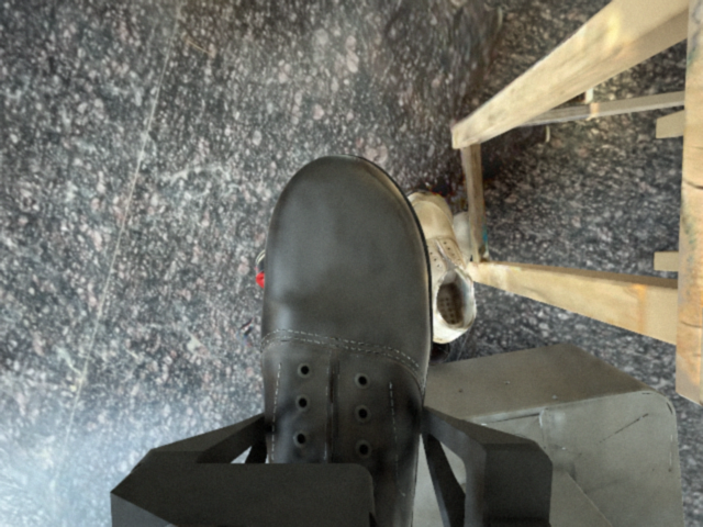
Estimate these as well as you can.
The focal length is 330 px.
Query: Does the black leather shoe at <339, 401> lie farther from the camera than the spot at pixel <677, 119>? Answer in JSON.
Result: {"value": false}
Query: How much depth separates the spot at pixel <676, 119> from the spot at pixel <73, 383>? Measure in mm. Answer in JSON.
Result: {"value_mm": 138}
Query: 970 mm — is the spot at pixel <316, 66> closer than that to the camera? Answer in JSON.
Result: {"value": true}
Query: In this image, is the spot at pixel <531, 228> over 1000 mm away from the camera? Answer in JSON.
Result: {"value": false}
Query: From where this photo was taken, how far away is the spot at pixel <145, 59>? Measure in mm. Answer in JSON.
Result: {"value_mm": 672}
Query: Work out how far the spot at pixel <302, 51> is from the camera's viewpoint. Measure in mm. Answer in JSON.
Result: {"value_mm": 662}
